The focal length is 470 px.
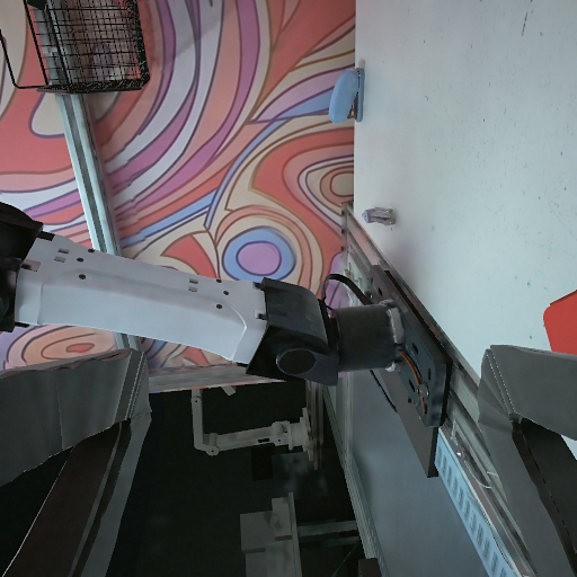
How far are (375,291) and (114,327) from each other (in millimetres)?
281

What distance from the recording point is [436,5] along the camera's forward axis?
34.0 centimetres

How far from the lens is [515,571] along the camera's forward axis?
296 mm

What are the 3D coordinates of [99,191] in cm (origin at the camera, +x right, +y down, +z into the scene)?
(-26.3, -13.6, 65.6)

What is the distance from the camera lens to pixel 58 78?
0.59 meters

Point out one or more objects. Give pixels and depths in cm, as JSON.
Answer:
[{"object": "black wire basket", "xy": [132, 87], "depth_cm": 50.6}, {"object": "blue stapler", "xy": [347, 79], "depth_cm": 54.7}]

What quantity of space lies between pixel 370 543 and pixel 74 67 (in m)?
0.83

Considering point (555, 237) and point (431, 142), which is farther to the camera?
point (431, 142)

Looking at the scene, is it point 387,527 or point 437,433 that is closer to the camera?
point 437,433

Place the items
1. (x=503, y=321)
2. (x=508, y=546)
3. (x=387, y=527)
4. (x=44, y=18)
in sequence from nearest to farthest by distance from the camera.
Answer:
(x=503, y=321)
(x=508, y=546)
(x=44, y=18)
(x=387, y=527)

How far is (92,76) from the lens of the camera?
595mm

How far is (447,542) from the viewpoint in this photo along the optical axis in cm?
42.6

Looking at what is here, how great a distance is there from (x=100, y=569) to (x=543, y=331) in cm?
24.1

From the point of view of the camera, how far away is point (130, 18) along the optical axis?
483 mm

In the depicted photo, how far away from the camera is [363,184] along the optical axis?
60.1 cm

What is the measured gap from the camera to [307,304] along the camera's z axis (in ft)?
1.43

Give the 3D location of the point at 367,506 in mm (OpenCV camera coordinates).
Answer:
(131, 360, 777)

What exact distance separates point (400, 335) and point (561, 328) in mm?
319
